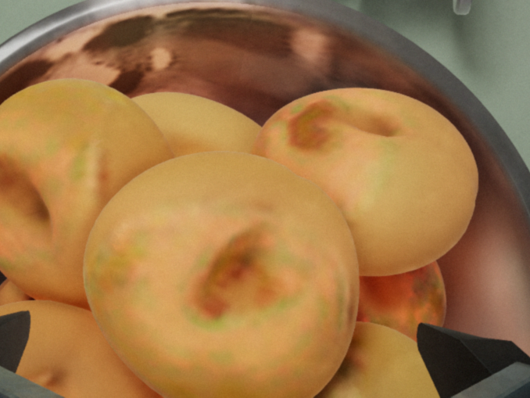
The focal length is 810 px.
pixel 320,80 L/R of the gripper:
Right
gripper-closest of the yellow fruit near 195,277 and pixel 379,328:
The yellow fruit near 195,277
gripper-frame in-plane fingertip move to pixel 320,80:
Right 5 cm, up 6 cm
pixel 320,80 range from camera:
37 cm
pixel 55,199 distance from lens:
28 cm
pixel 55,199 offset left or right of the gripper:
Left 6 cm
